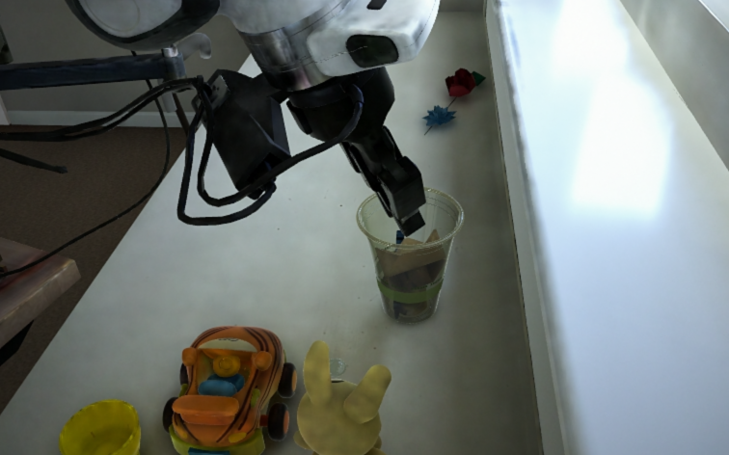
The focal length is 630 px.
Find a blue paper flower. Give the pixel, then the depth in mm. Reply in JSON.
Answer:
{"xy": [444, 117], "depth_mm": 944}

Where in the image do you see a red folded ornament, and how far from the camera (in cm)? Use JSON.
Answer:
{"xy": [467, 82], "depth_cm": 100.6}

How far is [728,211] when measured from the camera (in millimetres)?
259

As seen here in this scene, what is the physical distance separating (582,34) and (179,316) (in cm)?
45.1

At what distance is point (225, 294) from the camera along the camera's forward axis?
660 millimetres

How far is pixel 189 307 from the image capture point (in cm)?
64.7

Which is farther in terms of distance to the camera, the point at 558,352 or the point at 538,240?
the point at 538,240

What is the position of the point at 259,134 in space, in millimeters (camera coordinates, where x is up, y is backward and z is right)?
(59, -399, -66)

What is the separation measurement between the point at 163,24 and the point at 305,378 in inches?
9.56

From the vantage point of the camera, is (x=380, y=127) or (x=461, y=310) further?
(x=461, y=310)

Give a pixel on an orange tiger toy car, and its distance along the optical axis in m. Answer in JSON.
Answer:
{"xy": [221, 362], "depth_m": 0.513}

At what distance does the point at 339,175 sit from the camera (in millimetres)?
843

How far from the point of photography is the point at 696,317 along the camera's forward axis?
0.211 m

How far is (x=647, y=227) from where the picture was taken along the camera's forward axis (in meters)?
0.253

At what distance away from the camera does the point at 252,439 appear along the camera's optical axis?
1.577 ft

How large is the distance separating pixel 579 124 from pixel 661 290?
0.126m

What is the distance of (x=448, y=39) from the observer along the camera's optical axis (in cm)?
124.5

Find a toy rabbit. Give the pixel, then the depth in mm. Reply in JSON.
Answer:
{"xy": [358, 425], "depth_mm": 416}

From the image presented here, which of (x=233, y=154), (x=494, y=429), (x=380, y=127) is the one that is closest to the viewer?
(x=233, y=154)

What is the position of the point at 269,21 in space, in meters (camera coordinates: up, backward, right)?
(0.128, -0.392, -0.059)

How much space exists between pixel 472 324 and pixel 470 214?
186 mm
